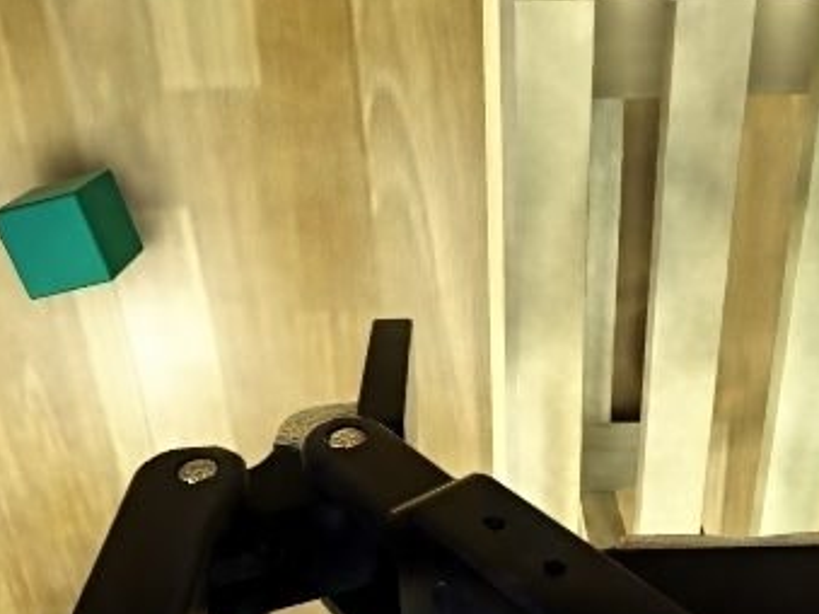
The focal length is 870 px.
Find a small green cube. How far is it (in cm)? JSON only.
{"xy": [66, 216], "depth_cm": 22.8}
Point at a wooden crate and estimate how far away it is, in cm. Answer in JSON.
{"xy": [564, 438], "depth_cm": 15.5}
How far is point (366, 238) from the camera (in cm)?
25.6
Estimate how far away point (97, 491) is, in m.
0.297
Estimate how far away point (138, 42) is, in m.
0.234
